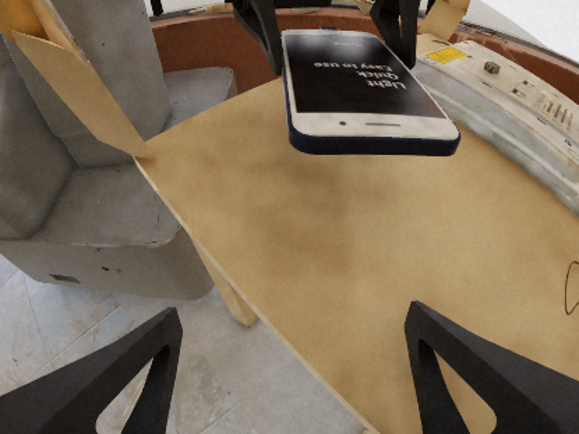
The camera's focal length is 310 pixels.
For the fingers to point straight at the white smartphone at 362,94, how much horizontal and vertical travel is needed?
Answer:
right 3.1 cm and up 7.7 cm
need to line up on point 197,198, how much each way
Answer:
left 6.1 cm and up 0.8 cm
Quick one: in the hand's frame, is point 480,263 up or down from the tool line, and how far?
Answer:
down 1.1 cm
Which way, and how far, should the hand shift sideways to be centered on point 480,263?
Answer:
right 11.7 cm
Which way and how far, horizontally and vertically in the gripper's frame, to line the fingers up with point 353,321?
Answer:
right 3.2 cm and down 2.8 cm
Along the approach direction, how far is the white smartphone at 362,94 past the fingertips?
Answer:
5.8 cm
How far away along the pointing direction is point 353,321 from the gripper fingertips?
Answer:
2.7 cm
